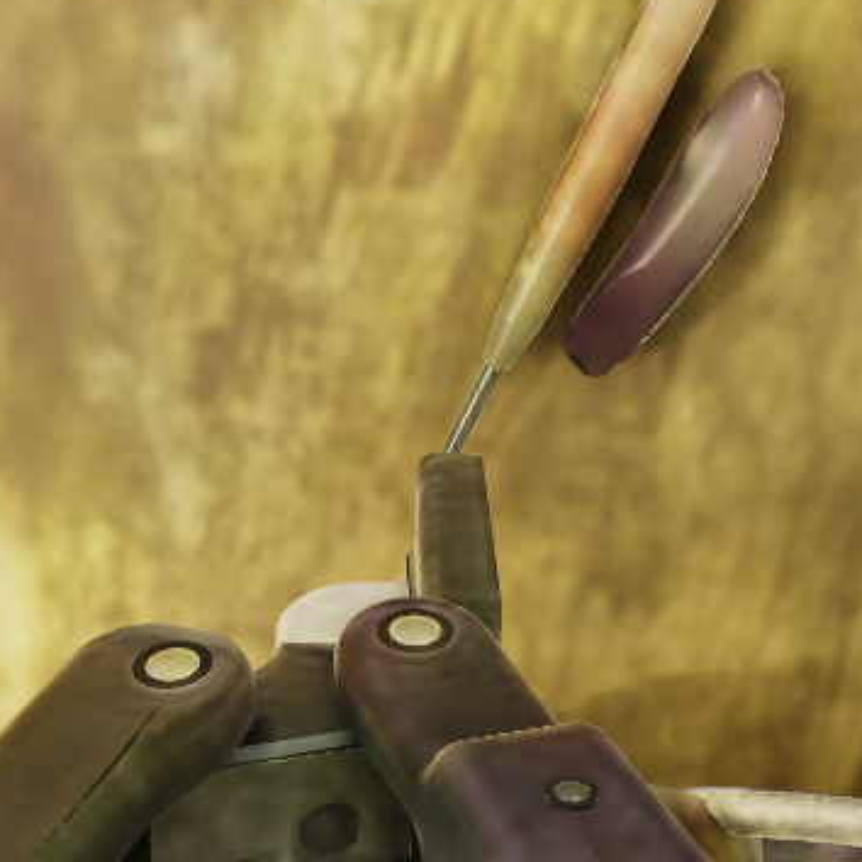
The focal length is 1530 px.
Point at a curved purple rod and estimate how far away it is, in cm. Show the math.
Location: (661, 278)
Endpoints: (589, 374), (775, 80)
Span in pixels = sqrt((775 - 589)^2 + (374 - 80)^2) = 348 px
Real span ≈ 5.2 cm
Distance from the camera = focal length * real span / span in pixels = 1530 * 5.2 / 348 = 22.9 cm
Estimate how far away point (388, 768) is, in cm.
10.8
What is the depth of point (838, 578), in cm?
24.7
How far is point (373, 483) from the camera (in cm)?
24.5
